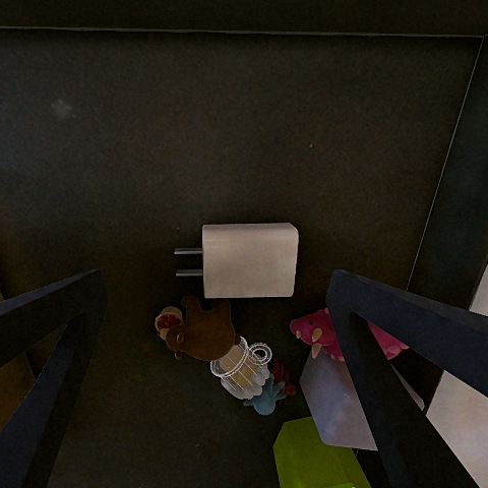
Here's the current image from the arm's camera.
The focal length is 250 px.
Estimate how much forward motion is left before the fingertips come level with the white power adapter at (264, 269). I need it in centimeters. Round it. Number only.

3

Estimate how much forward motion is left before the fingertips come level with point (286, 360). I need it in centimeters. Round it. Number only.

3

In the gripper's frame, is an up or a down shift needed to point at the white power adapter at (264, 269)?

down

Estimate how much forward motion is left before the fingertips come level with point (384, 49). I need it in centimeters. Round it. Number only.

6

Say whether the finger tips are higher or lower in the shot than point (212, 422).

higher

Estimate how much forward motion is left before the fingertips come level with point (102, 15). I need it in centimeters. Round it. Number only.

5

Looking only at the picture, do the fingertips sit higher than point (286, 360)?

yes

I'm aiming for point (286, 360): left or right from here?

right

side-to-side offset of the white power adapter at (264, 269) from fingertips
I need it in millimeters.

right 23

